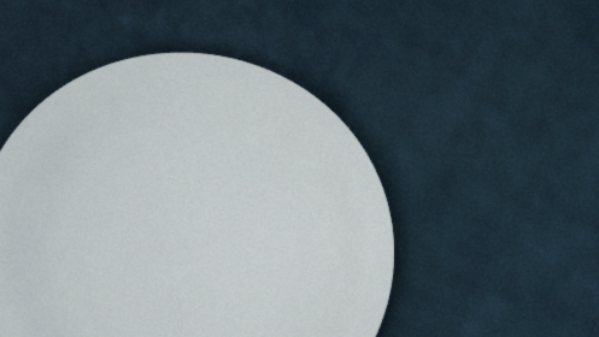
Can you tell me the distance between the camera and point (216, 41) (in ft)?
3.268

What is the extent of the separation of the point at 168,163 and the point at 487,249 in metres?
0.170

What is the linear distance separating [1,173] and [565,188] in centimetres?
29.1

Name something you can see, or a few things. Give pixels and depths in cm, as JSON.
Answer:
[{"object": "white plate", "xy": [125, 287], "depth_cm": 94.9}]

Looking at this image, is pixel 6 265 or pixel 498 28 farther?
pixel 498 28

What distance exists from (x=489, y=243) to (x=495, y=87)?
0.282ft

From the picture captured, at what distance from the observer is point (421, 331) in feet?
3.159

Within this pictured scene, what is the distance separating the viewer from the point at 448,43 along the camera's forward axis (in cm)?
101.0

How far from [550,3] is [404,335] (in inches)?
7.96

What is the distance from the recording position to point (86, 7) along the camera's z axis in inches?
39.12

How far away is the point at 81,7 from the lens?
39.11 inches

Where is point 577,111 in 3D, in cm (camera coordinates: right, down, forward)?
(14.8, -3.0, 100.7)

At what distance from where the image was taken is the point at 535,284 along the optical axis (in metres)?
0.977

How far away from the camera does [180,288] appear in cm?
95.2

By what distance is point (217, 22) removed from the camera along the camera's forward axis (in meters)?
0.999

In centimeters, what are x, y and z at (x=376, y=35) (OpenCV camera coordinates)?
(4.1, -7.1, 100.7)
